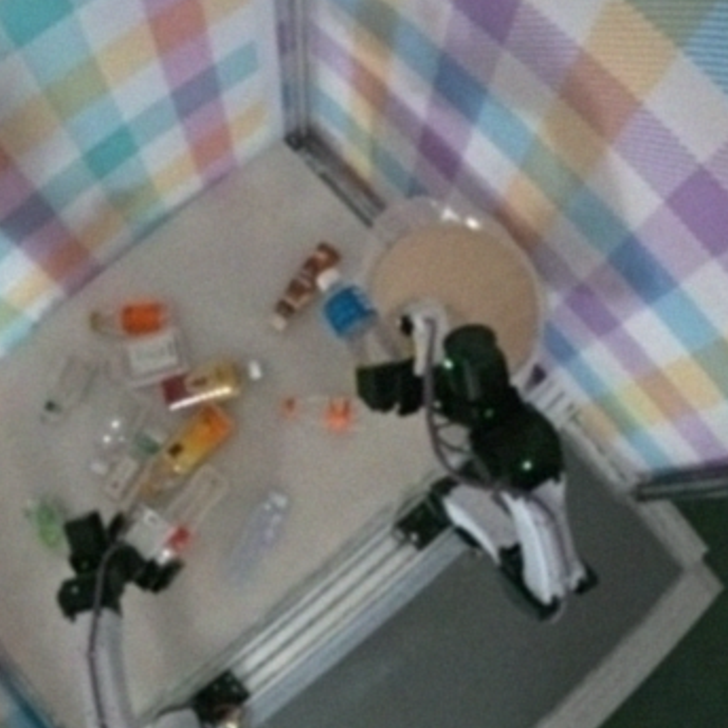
camera-to-surface at (451, 155) distance (centimeters) ... 96.4
nearer item, the surface at (379, 498) vs the plastic bottle @ (365, 343) ... plastic bottle @ (365, 343)
line length the plastic bottle @ (365, 343) to the surface at (7, 170) (centimeters) ... 58.1
the surface at (49, 405) depth from viewpoint (centimeters) ... 110.6
the surface at (612, 352) depth value (centimeters) ... 96.6
depth order the surface at (7, 170) vs the surface at (316, 81) - farther ... surface at (316, 81)
distance from the surface at (100, 710) to the surface at (451, 155) (centimeters) ... 92.6
